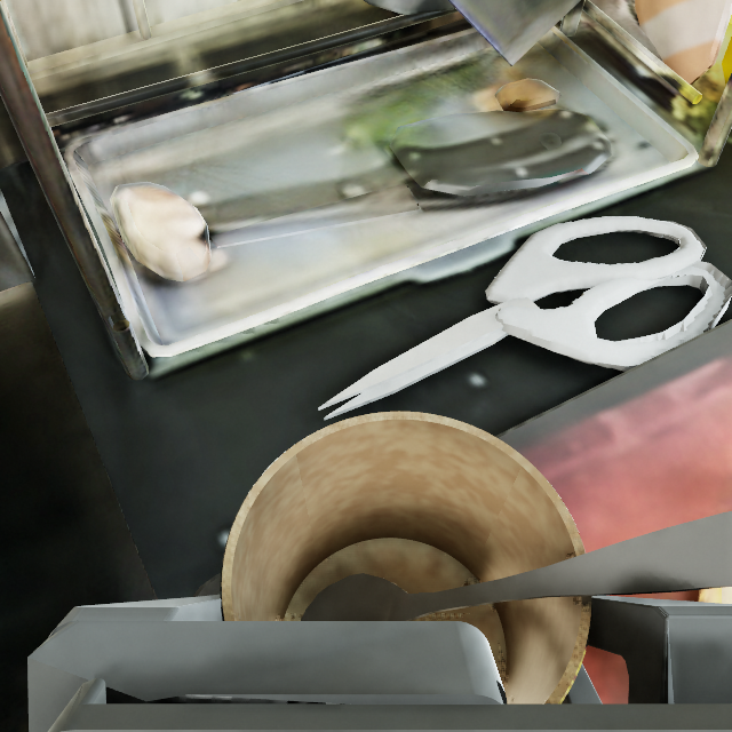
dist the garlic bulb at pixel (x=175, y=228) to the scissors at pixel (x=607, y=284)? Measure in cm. 19.5 cm
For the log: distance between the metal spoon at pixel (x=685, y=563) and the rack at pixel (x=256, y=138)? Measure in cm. 33.8 cm
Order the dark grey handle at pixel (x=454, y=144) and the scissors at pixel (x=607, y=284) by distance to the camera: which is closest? the scissors
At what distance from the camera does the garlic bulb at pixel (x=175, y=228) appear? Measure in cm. 34.8 cm
